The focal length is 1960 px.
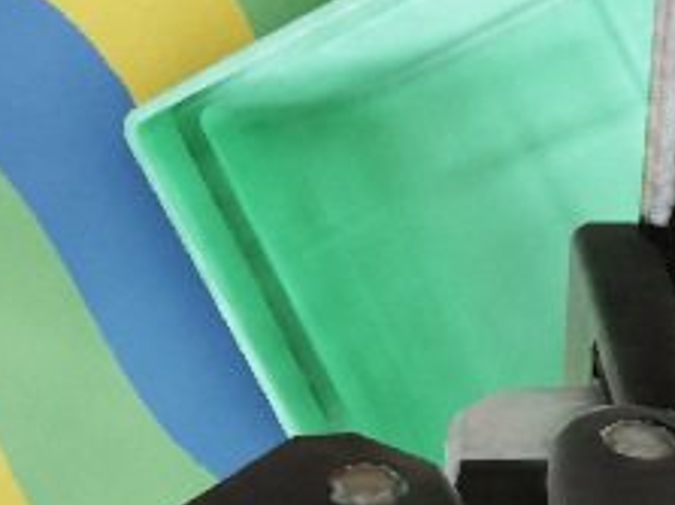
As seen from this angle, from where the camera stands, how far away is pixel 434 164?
283 millimetres

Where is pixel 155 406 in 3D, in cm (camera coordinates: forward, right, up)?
(29.2, -2.7, -2.3)

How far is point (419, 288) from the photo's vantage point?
0.938 feet

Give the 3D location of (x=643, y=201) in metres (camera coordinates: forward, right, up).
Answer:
(0.163, 0.025, 0.004)

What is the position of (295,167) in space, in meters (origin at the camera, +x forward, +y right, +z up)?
(0.281, -0.006, 0.012)

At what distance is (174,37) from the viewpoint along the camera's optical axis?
0.943 feet

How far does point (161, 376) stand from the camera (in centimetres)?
29.2

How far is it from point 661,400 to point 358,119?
150mm

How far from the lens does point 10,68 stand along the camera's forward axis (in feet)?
0.935

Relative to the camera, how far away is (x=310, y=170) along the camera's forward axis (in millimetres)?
282

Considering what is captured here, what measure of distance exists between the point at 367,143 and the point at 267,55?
0.029m

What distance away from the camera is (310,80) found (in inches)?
10.71

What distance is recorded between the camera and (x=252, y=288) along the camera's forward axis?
27.0 centimetres

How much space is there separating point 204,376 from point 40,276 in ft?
0.093

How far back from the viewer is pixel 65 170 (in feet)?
0.944
